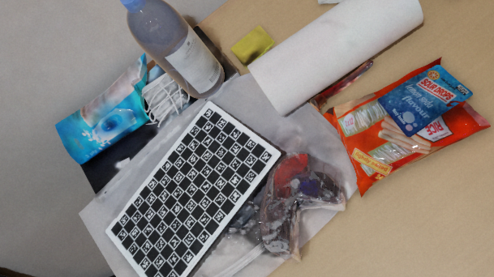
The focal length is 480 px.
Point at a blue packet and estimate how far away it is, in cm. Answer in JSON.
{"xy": [433, 90], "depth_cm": 74.8}
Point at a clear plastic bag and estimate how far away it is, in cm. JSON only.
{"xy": [294, 174], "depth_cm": 73.7}
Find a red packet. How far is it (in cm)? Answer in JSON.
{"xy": [387, 152], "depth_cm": 72.2}
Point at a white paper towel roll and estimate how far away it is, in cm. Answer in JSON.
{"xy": [374, 23], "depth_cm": 75.2}
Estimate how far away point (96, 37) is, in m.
0.900
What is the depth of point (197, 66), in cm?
80.9
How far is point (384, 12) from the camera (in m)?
0.750
